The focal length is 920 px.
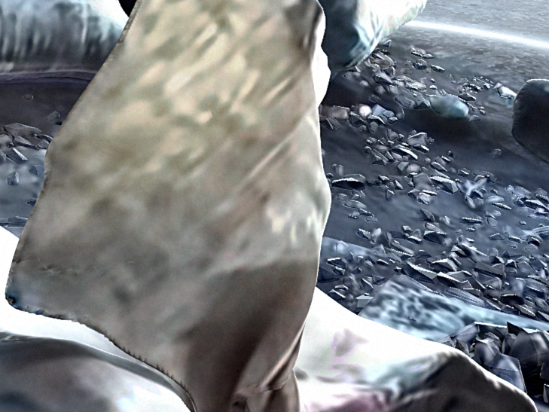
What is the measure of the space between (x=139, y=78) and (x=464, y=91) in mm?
1107

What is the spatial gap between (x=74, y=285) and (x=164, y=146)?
67 millimetres

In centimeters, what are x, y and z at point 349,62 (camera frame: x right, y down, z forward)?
(9.7, -18.6, 121.0)

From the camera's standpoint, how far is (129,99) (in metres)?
0.374

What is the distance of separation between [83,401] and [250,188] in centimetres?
10.5

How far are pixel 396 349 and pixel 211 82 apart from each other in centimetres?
19.4

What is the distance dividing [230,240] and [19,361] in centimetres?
10.4

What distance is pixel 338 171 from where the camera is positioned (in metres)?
1.148

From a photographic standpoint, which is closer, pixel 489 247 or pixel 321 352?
pixel 321 352

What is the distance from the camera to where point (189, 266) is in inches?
14.36

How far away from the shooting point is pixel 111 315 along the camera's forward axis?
36.8 centimetres

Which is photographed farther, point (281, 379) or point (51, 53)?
point (51, 53)

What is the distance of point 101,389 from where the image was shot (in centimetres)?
35.3

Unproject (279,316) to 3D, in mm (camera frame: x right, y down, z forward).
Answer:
(2, 48, 396)

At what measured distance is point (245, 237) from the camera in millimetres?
366

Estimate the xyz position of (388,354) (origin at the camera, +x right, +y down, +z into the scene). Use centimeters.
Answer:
(6.0, 7.7, 48.1)

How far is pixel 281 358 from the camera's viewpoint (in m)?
0.412

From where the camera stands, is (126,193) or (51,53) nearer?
(126,193)

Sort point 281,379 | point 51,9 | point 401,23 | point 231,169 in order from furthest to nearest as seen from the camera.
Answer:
point 401,23 → point 51,9 → point 281,379 → point 231,169

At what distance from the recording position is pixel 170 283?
1.208ft

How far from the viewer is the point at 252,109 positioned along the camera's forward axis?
1.186 feet

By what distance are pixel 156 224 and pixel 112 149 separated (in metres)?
0.038

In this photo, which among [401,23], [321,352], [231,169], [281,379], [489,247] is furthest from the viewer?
[401,23]
